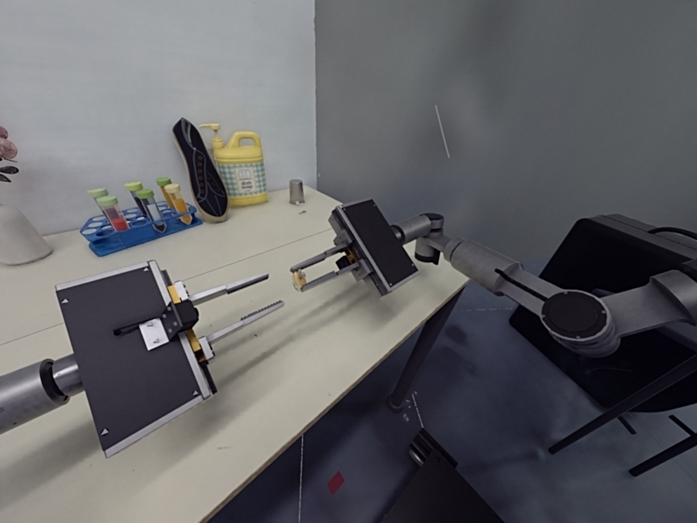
**Question:** how far apart the yellow detergent bottle at (248, 186) and the blue test tube rack at (101, 243)
Measure in centimeters. Use a full sentence.
**Answer:** The yellow detergent bottle at (248, 186) and the blue test tube rack at (101, 243) sit about 40.8 cm from each other.

**Question:** Does point (457, 109) fall at a range of less than 200 cm from the camera?
**Answer:** Yes

**Question:** what is distance of the yellow detergent bottle at (248, 186) to the camera
Measure in centimeters. Use a full sentence.
**Answer:** From the viewpoint of this photo, the yellow detergent bottle at (248, 186) is 80.3 cm away.

**Question:** Now find how far point (193, 468) is from point (569, 371). Measure in centimeters. Use a full sentence.
**Answer:** The estimated distance from point (193, 468) to point (569, 371) is 159.9 cm.

**Question:** how far apart point (641, 476) and point (514, 376)
Measure in centimeters. Use a full sentence.
**Answer:** Taking depth into account, point (641, 476) and point (514, 376) are 46.4 cm apart.

